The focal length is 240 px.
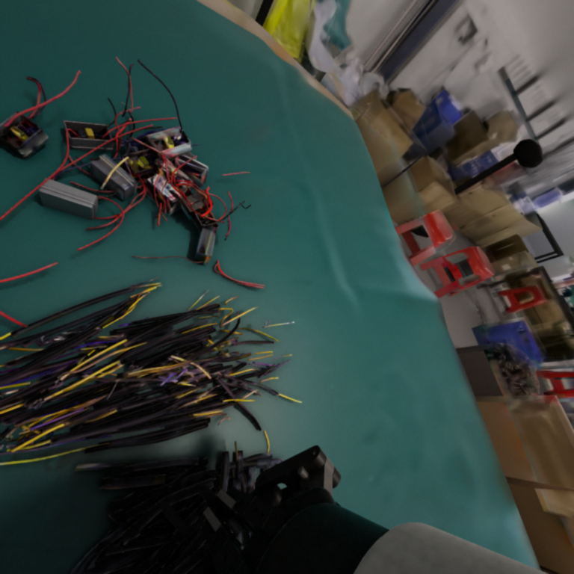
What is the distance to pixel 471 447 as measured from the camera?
517mm

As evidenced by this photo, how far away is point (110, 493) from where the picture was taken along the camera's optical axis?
0.211 m

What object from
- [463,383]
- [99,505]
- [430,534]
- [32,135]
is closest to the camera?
[430,534]

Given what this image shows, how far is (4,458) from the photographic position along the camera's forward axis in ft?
0.615

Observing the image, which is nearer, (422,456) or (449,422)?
(422,456)

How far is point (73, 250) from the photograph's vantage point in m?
0.261

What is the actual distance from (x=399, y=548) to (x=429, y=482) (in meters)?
0.482

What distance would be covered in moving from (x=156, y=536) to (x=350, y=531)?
22.3 cm

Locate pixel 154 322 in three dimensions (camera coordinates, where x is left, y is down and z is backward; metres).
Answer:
(0.149, 0.040, -0.270)

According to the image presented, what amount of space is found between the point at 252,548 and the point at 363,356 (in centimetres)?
34.6

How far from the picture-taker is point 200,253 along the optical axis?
1.003ft

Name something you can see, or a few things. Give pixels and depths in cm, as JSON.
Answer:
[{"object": "open module", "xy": [77, 133], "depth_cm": 30.1}, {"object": "grey module", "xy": [70, 196], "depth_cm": 25.3}]

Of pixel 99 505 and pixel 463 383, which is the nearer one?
pixel 99 505

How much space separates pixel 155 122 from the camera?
0.380 m

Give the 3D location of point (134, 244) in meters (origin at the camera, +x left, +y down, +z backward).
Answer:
(0.188, -0.052, -0.297)

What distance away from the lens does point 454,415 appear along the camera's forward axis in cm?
52.6

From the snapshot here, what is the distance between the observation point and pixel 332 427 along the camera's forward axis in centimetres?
35.2

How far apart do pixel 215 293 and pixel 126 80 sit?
37.3 cm
